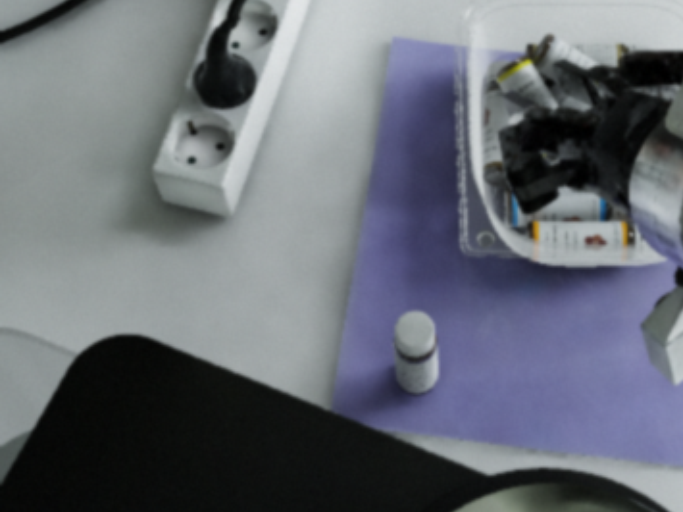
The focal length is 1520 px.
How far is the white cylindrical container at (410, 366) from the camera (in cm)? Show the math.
True size ≈ 2.2 cm
Opposite edges: (396, 368), (436, 364)
Size in the image = sqrt((436 - 396)^2 + (368 - 364)^2) = 40 px
Depth = focal length * true size / size in the image = 1520 * 2.2 / 40 = 83.6 cm
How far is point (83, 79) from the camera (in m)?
0.962
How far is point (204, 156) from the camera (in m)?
0.914
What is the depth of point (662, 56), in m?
0.858
